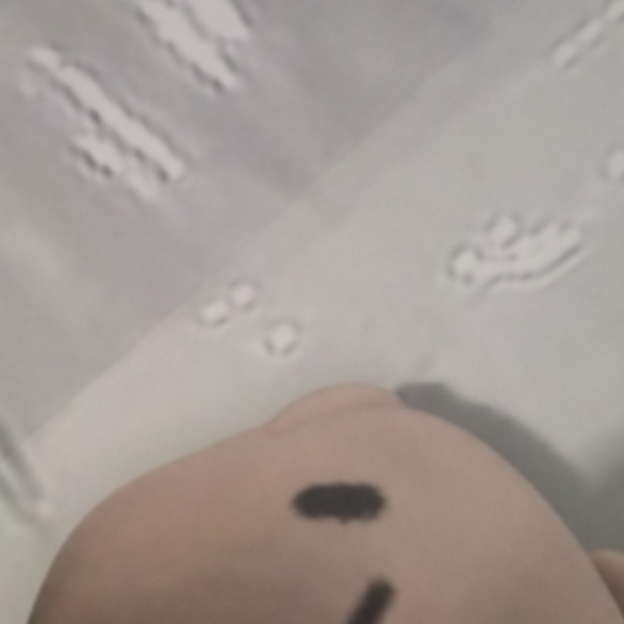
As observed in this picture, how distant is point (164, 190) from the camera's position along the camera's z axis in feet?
0.52

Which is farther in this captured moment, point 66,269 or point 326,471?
point 66,269

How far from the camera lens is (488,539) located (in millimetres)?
88

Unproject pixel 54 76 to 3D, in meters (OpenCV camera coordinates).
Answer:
(-0.050, -0.045, 0.161)

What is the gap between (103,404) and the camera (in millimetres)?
153

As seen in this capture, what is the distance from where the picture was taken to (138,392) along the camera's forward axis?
153mm

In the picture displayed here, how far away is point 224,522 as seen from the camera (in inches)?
3.47

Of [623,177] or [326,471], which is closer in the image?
[326,471]

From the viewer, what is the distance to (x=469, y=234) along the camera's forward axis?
15.5 centimetres

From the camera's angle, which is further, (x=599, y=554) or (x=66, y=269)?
(x=66, y=269)

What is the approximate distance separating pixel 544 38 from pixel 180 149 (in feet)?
0.24

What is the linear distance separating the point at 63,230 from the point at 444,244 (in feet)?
0.24

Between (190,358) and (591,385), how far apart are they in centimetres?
7.6

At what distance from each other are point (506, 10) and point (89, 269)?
0.310ft

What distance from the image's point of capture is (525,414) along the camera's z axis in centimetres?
15.1

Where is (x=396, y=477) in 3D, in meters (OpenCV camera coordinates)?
(0.010, 0.019, 0.091)

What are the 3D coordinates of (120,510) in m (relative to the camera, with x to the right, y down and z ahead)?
(-0.024, 0.025, 0.099)

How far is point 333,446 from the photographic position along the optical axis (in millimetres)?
96

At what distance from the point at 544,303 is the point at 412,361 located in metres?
0.03

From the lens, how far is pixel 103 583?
0.09 m
